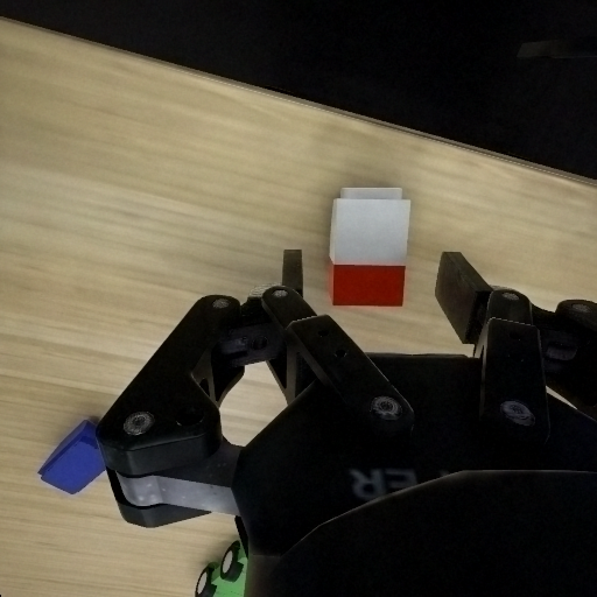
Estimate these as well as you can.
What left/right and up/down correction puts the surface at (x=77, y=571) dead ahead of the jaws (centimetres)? left by 25.3 and down by 35.7
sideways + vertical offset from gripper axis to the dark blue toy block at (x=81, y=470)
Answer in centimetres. left by 18.0 and down by 16.0
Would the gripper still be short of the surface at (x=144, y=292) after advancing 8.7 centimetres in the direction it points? No
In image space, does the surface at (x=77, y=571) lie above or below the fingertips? Below
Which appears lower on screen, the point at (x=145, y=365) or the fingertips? The point at (x=145, y=365)
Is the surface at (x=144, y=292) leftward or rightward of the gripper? left
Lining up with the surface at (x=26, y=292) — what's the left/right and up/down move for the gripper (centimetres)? left by 18.7 and down by 3.4
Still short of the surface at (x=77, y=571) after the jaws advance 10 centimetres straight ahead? No
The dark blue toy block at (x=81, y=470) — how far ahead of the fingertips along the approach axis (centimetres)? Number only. 1.3
